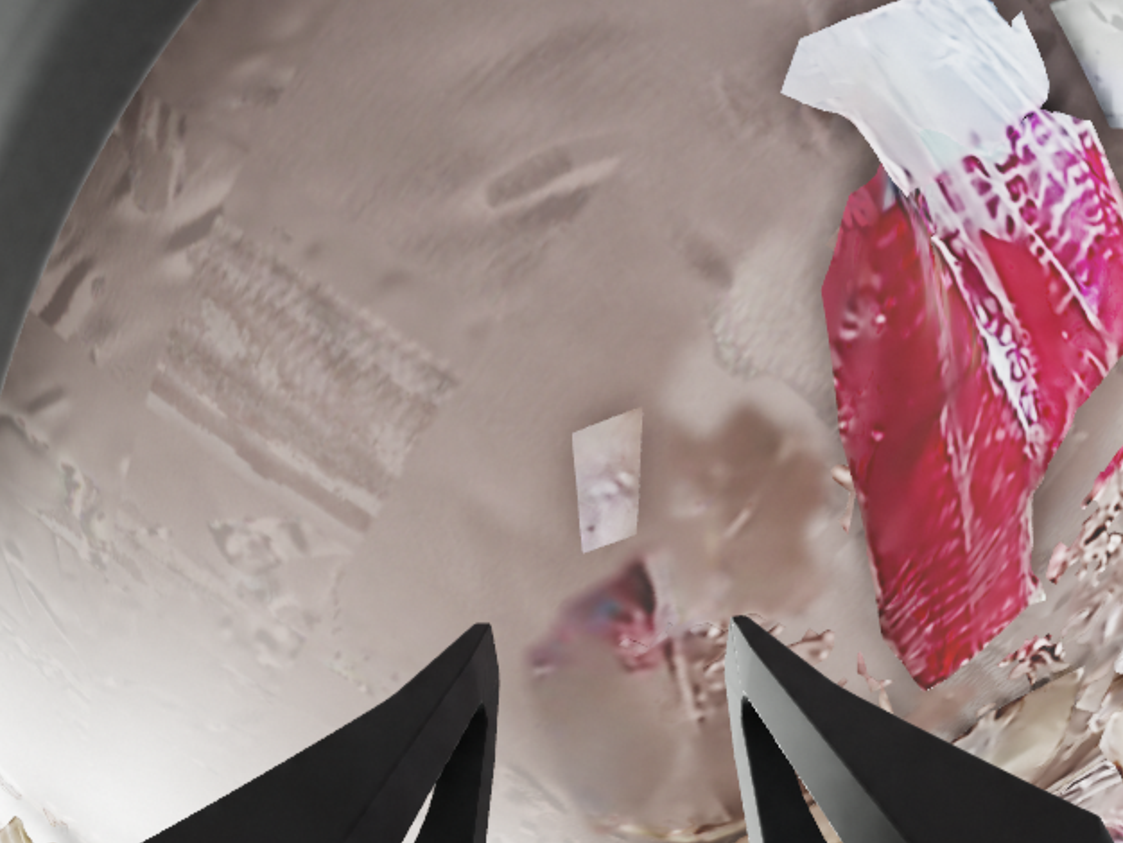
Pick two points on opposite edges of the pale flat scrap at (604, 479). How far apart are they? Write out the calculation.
Physical span ≈ 1.8 cm
Endpoints: (576, 479), (640, 479)
Span in the image = 640 - 576 = 64 px
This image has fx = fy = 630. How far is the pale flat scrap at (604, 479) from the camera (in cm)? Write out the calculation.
Depth = focal length × physical span / span in the image = 630 × 1.8 / 64 = 17.7 cm
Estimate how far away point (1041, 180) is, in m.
0.139
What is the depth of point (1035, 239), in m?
0.146
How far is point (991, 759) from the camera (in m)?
0.257
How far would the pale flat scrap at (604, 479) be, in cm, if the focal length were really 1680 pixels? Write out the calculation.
Depth = focal length × physical span / span in the image = 1680 × 1.8 / 64 = 47.2 cm
